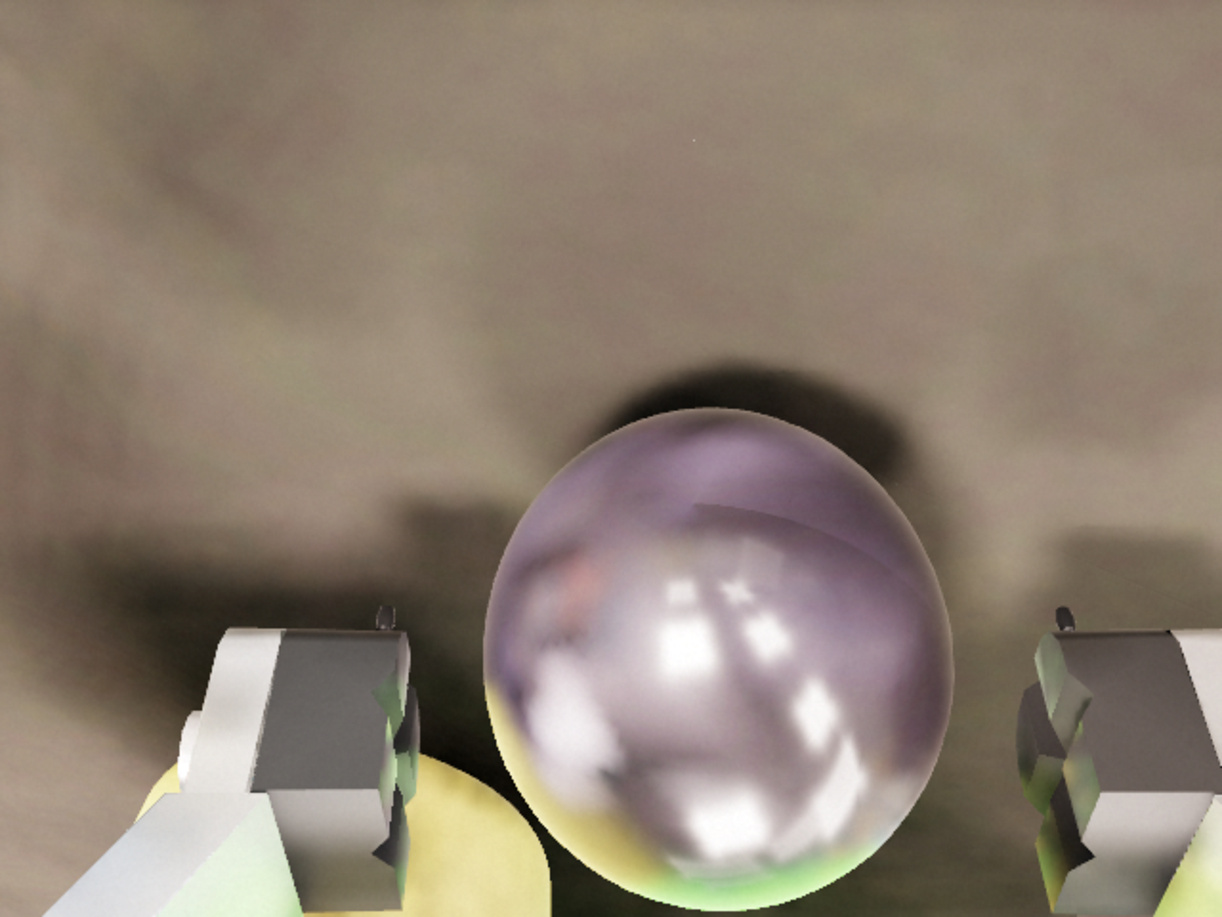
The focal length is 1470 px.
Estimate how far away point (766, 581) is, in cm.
10.3
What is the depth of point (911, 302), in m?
0.118
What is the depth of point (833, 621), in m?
0.104
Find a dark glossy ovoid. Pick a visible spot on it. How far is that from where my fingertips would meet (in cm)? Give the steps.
Where the fingertips would meet: at (720, 670), depth: about 12.7 cm
Dark glossy ovoid: at (743, 633), depth: about 10.2 cm
Forward = object depth - fingertip depth = 10.2 - 12.7 = -2.5 cm
Right of the fingertips: about 0.0 cm
Down from the fingertips: about -0.6 cm
Straight-line distance = sqrt(forward^2 + right^2 + down^2) = sqrt((-2.5)^2 + 0.0^2 + (-0.6)^2) = 2.6 cm
